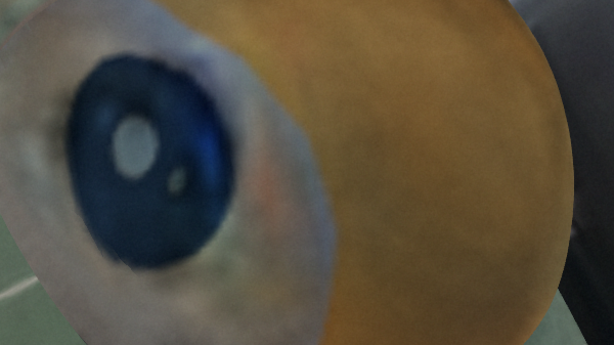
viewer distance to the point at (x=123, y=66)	10.6 centimetres
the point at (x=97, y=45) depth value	10.6 centimetres
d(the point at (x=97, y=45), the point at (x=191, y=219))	2.5 centimetres
